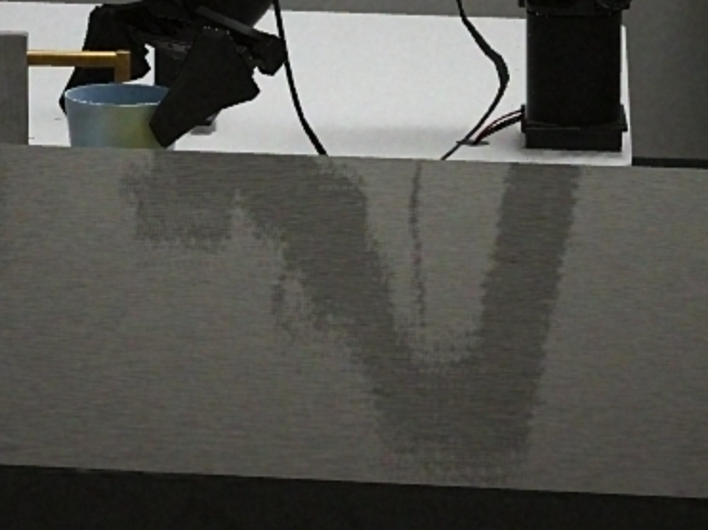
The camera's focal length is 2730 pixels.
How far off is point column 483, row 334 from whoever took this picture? 1144 millimetres
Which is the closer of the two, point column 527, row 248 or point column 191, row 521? point column 191, row 521
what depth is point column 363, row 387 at 1061 millimetres
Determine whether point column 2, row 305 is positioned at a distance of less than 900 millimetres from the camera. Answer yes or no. no
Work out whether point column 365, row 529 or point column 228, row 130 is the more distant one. point column 228, row 130
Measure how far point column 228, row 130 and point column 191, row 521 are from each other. 1171 millimetres
